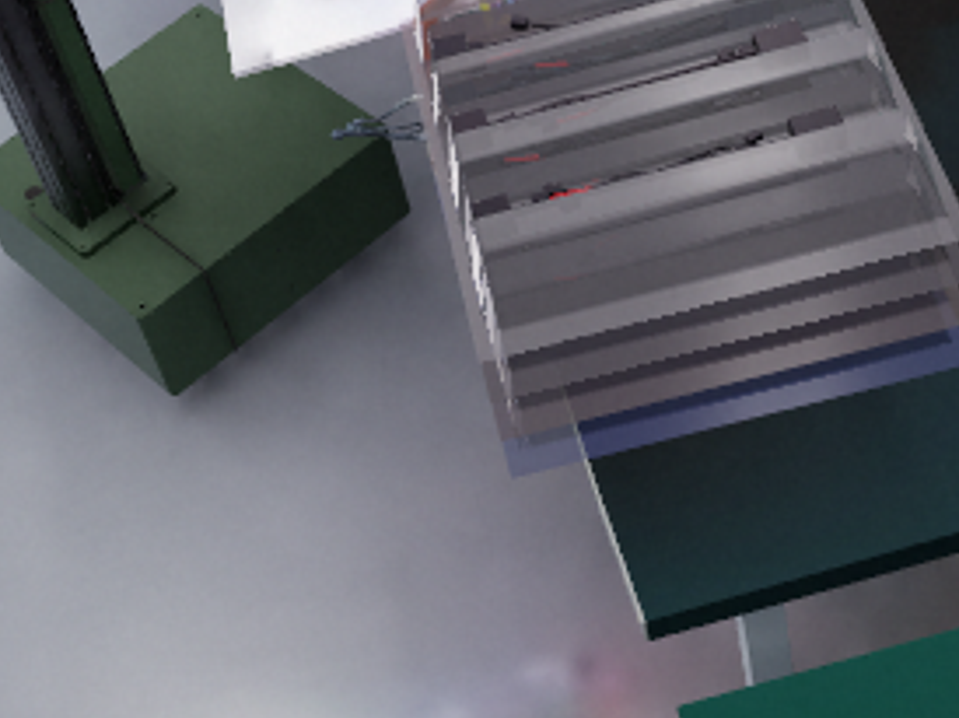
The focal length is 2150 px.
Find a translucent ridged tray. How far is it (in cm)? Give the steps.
Location: (502, 260)
Opposite edges: (434, 172), (888, 55)
Span in pixels = sqrt((888 - 434)**2 + (172 - 55)**2) = 469 px
Physical span ~ 47.2 cm
Distance = focal length * physical span / span in pixels = 2150 * 47.2 / 469 = 216.4 cm
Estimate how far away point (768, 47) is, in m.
2.180
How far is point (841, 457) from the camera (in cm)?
211.2
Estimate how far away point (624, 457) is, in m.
2.167
